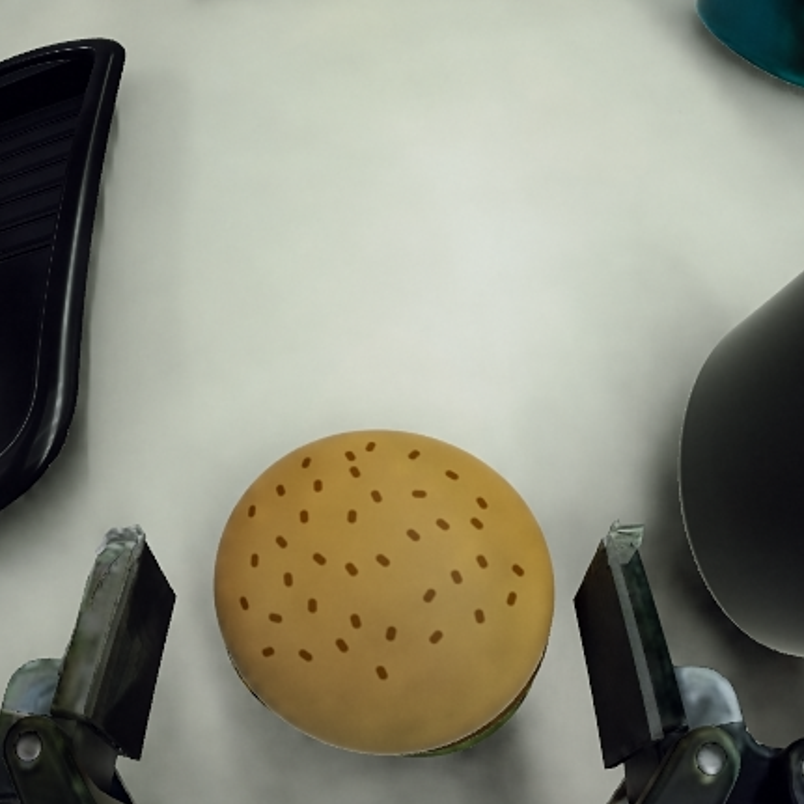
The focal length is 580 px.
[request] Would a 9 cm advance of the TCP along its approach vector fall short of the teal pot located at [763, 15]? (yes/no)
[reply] Yes
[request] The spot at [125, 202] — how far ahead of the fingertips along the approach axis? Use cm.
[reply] ~14.4 cm
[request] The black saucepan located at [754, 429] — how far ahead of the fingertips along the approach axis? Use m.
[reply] ~0.006 m
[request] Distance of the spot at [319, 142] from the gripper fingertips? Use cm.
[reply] ~16.9 cm
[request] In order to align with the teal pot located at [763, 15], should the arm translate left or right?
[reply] Right
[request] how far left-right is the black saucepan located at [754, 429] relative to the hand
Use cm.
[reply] Right by 8.2 cm
